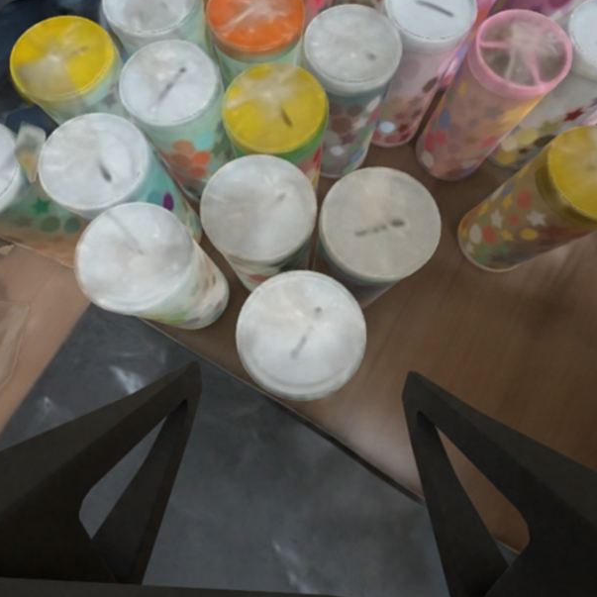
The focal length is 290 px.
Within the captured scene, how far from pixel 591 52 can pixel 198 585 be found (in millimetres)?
428

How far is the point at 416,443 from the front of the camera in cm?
10.2

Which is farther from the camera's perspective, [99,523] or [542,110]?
[542,110]

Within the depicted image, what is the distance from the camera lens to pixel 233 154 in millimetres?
226

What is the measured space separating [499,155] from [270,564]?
37.5 cm

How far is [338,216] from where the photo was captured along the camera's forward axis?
0.152m

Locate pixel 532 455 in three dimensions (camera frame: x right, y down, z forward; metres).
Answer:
(0.049, 0.033, 0.060)

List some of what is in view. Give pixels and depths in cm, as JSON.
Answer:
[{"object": "yellow lidded jar", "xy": [508, 245], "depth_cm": 21.2}, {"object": "pink lidded jar", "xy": [489, 115], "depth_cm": 20.1}]

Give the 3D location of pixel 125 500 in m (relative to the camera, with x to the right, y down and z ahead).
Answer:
(-0.051, 0.059, 0.084)

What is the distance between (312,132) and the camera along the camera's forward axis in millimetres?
168

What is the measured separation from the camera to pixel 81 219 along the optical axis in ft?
0.693

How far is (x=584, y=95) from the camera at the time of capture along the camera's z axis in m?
0.199

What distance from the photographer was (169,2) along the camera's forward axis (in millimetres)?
186

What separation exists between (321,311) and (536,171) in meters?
0.157

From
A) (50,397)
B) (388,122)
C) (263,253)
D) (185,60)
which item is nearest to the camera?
(263,253)

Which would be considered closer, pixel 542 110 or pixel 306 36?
pixel 306 36

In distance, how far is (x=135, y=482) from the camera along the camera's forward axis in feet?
0.285
